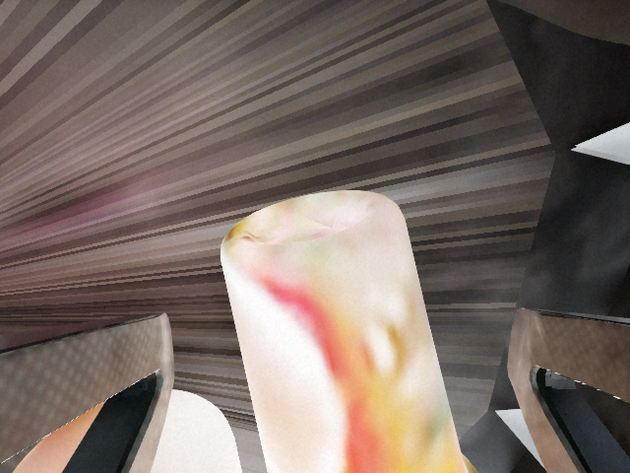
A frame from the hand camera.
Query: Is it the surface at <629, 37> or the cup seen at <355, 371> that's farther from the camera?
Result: surface at <629, 37>
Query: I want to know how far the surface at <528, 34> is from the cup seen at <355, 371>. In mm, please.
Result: 85
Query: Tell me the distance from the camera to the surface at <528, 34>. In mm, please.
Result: 92
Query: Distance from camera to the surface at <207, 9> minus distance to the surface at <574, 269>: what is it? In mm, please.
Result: -57
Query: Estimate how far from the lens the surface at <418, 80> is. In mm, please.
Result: 89
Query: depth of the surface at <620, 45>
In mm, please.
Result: 100
